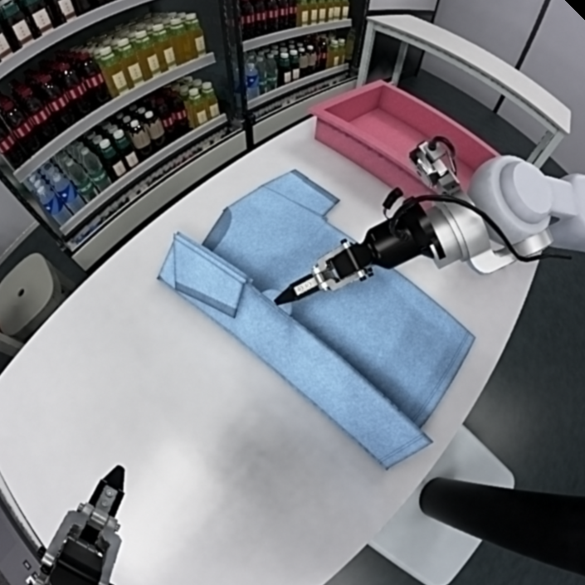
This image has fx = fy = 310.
Is the surface at (450, 367) less than 90 cm out from the lens? (yes/no)
Answer: yes
For my depth test, please say which of the shirt at (407, 338) and the table at (473, 58) is the farther object.
Answer: table
What depth would a depth sensor at the camera report for the surface at (293, 261)? I need it in cm. Digits only.
Answer: 46.9
is the surface at (529, 450) behind the surface at (503, 310) depth-wise
(yes/no)
Answer: yes
Which would the camera see as farther away: the surface at (10, 290) or the surface at (163, 572)?
Answer: surface at (10, 290)
